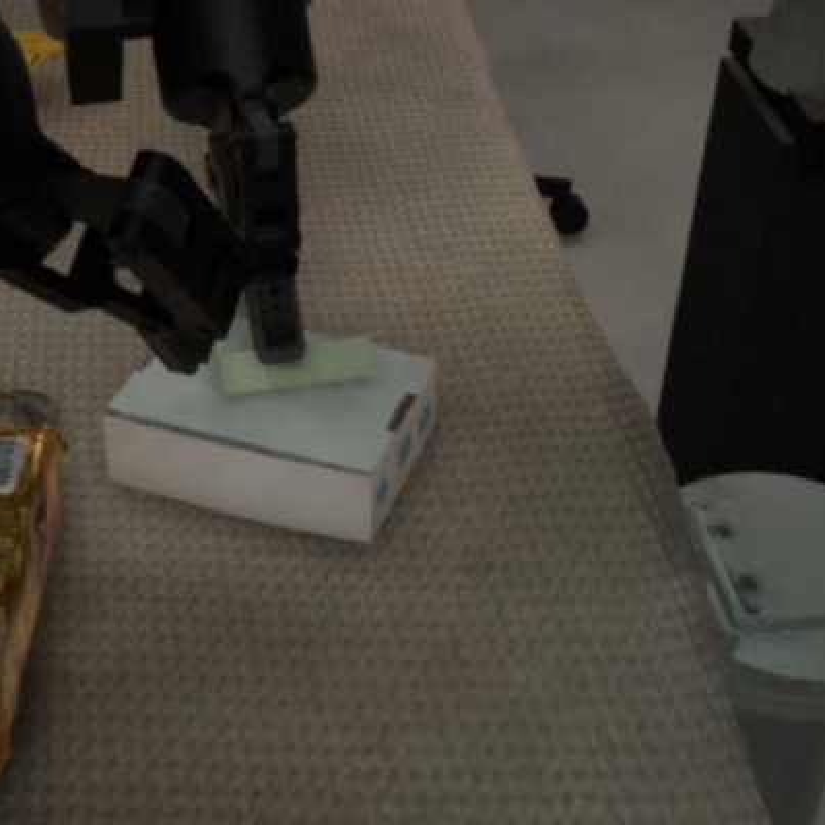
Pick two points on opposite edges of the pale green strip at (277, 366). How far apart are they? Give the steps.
True size: about 7.2 cm
Opposite edges: (216, 374), (371, 356)
Size in pixels = sqrt((371 - 216)^2 + (374 - 356)^2) = 156 px
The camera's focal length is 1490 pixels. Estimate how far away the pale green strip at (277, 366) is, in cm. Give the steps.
Depth = focal length * true size / size in pixels = 1490 * 7.2 / 156 = 68.8 cm
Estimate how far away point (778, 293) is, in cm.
104.2
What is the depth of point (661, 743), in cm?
56.8
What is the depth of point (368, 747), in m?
0.567
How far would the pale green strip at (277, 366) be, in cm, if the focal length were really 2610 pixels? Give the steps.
Depth = focal length * true size / size in pixels = 2610 * 7.2 / 156 = 120.5 cm
